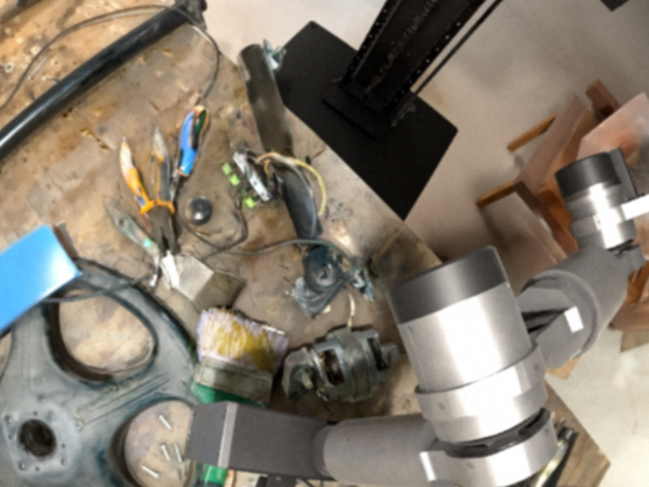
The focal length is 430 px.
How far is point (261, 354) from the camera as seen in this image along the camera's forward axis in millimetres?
483

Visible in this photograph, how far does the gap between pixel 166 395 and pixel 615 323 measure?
1.226 metres

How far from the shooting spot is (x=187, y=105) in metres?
0.544

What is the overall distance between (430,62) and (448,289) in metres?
0.720

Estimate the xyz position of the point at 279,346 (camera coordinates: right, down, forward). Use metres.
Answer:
(-0.053, 0.122, 0.497)

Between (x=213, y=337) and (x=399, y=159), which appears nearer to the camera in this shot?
(x=213, y=337)

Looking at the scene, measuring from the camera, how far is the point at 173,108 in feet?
1.765

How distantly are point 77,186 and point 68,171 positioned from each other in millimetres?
27

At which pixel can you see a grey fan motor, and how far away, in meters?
(346,357), 0.447 meters

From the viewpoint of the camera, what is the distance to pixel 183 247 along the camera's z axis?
0.507 metres

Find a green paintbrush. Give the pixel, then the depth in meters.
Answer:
[232,373], 0.459 meters

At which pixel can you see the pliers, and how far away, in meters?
[156, 219], 0.475 meters

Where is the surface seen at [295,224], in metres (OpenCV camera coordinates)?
(-0.035, -0.023, 0.512)

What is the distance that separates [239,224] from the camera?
1.727 ft

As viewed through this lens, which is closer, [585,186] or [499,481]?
[499,481]

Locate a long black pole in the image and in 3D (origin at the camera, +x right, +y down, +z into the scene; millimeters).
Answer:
(51, 101), at (-355, -187, 462)

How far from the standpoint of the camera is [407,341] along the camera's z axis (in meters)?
0.176

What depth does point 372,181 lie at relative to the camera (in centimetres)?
99.9

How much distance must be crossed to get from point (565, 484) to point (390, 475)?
24.46 inches

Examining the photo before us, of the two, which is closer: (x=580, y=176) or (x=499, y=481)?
(x=499, y=481)

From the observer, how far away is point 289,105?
98.4cm
